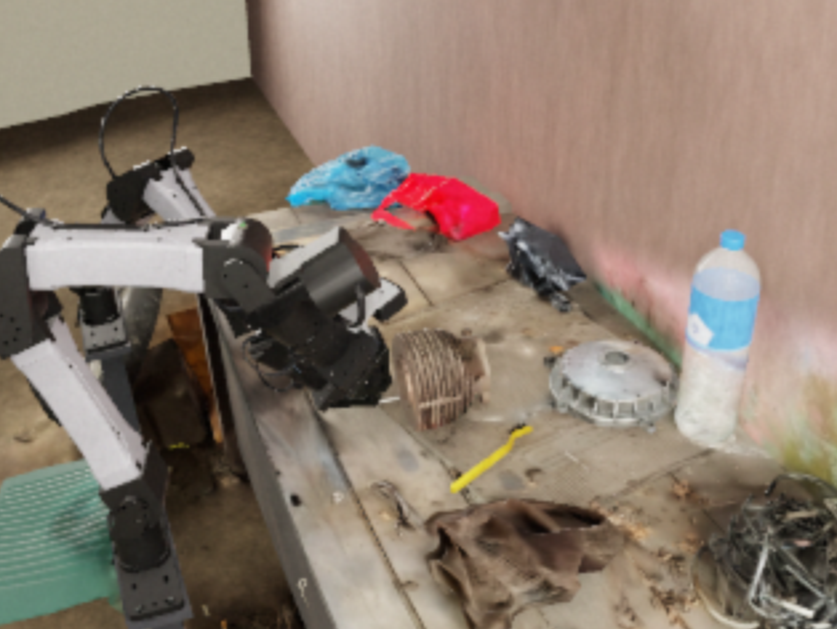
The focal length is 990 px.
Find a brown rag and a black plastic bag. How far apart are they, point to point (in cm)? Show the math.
Brown rag: pixel (491, 545), depth: about 115.1 cm
Black plastic bag: pixel (553, 265), depth: about 166.3 cm
Gap in the image plane: about 39.4 cm
Depth gap = 166.3 - 115.1 = 51.2 cm
Distance = sqrt(gap in the image plane^2 + depth gap^2) = sqrt(39.4^2 + 51.2^2) = 64.6 cm
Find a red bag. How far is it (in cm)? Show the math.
Position in the image: (470, 206)
Edges: (392, 194), (500, 222)
Size in pixels = sqrt((500 - 392)^2 + (222 - 194)^2) = 112 px
Real size: about 22.5 cm
Depth = focal length * real size / size in pixels = 990 * 22.5 / 112 = 198.9 cm
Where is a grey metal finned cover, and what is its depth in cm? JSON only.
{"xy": [633, 390], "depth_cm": 138.6}
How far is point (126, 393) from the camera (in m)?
1.642
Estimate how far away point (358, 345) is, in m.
1.030
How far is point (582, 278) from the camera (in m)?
1.738
